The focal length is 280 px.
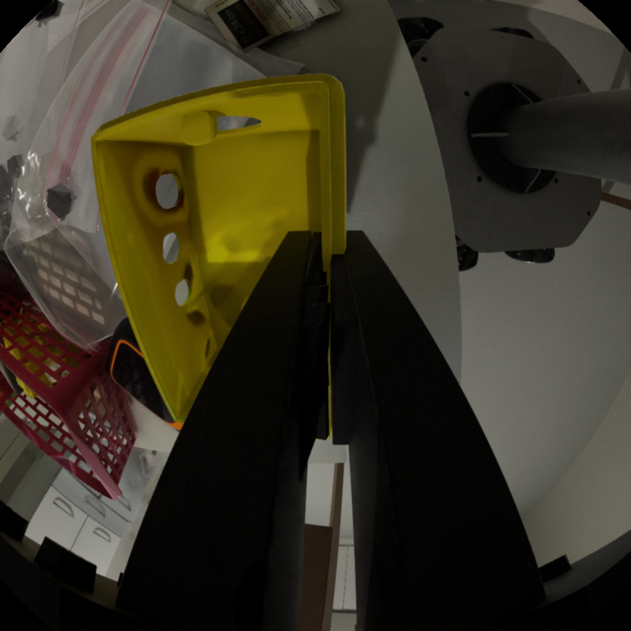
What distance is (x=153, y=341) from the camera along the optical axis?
7.8cm

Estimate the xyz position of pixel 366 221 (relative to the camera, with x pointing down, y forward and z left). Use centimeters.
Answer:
(-4.8, 13.9, -2.6)

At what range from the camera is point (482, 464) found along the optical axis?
1.6 cm

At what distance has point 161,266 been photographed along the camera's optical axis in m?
0.080

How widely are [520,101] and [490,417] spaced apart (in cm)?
140.7

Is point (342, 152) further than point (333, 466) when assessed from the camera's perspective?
No

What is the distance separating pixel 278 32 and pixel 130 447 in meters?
0.389

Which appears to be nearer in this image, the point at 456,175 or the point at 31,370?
the point at 31,370

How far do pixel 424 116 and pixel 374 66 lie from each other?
0.035 metres

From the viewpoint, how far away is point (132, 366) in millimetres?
168

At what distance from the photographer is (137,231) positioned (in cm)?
6.7

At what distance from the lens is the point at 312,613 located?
0.320 meters

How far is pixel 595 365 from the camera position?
99.8 centimetres

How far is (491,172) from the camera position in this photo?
0.453m

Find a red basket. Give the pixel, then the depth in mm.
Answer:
(90,374), 167 mm

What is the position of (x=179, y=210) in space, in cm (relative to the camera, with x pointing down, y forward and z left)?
(-3.6, 8.6, 4.7)

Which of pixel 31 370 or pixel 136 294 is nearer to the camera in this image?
pixel 136 294

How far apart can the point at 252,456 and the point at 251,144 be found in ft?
0.301
